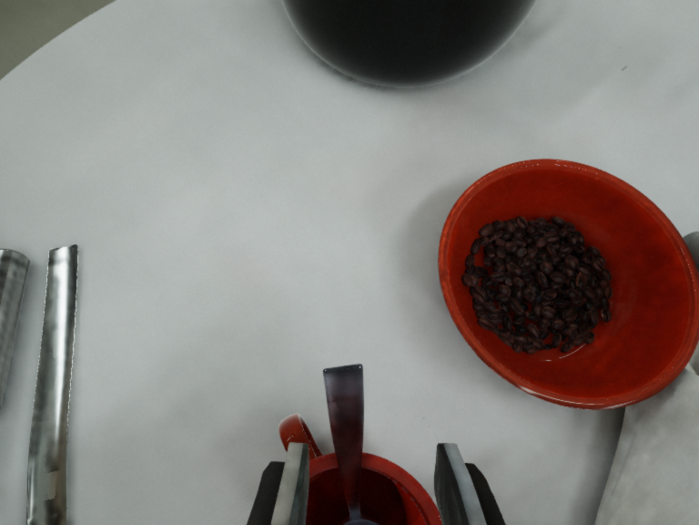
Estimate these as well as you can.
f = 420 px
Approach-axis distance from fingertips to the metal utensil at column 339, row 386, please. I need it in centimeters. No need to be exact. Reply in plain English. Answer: Looking down the gripper's axis, the fingertips are behind the metal utensil at column 339, row 386 by 2 cm.
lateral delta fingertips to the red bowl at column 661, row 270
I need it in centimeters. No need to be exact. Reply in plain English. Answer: Laterally, the red bowl at column 661, row 270 lies away from the gripper tips by 20 cm right.
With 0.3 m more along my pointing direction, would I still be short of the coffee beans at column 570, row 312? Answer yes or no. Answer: No.
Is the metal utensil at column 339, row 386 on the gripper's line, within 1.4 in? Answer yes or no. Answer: Yes.
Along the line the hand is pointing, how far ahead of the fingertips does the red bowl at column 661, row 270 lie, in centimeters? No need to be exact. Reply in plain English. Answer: To be level with the red bowl at column 661, row 270, the gripper must still advance 14 cm.
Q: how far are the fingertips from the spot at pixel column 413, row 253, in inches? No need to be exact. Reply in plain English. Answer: Right now, the spot at pixel column 413, row 253 is 8 in from the gripper tips.
